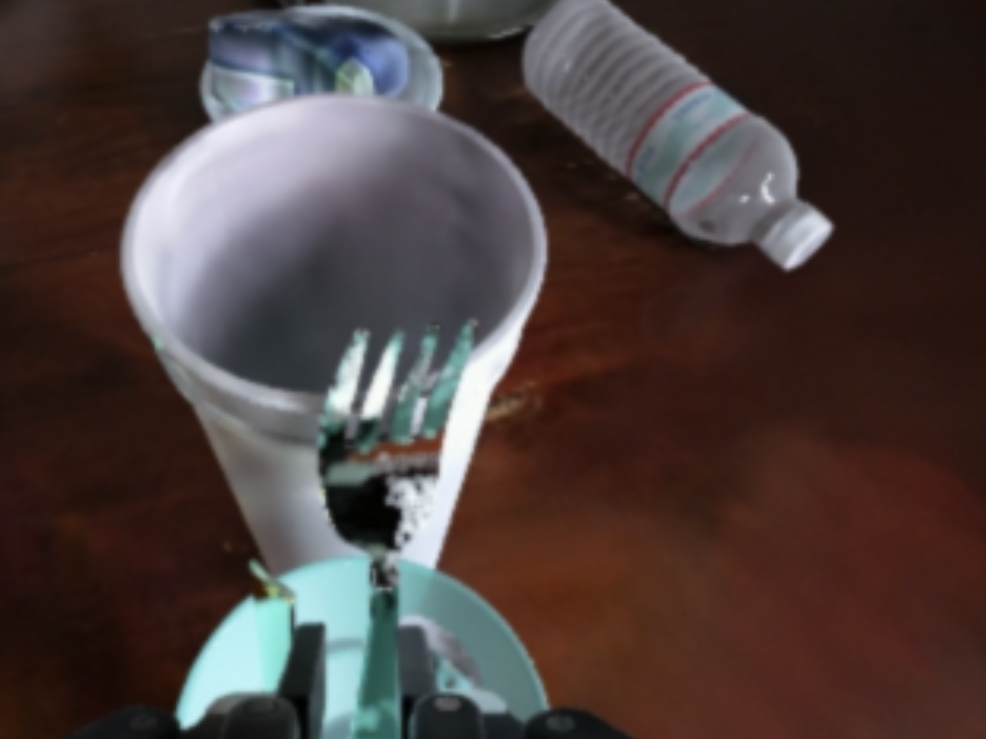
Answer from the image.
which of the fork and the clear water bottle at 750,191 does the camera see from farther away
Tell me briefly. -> The clear water bottle, I'd say.
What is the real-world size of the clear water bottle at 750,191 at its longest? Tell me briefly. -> About 17.2 centimeters.
